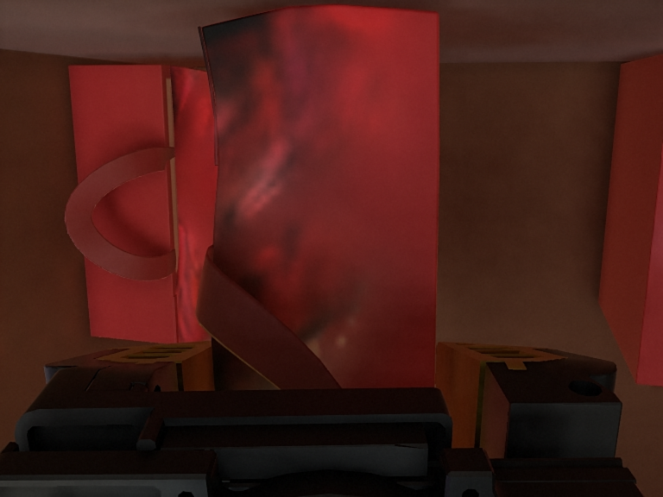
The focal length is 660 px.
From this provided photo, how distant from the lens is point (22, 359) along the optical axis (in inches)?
13.80

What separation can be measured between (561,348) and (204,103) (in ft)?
0.98

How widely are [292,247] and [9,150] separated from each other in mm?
231

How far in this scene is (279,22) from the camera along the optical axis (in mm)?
152

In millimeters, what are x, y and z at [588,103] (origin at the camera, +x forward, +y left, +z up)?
(435, -168, 95)

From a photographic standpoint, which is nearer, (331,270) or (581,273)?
(331,270)

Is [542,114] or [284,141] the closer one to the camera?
[284,141]

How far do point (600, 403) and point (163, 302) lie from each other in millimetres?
308

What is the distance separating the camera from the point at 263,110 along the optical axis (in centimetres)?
15.7

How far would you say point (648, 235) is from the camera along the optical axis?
1.057ft

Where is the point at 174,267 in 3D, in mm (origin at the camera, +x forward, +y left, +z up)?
(385, 91, -11)

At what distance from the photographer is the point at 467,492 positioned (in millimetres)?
96

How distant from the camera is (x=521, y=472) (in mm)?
101

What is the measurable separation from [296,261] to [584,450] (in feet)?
0.25

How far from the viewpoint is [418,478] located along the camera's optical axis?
100 mm

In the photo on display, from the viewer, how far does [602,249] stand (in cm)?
45.3

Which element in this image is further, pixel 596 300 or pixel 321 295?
pixel 596 300

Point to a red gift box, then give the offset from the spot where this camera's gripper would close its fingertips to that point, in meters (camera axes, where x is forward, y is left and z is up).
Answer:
(349, 131), offset (-0.040, -0.004, 0.062)
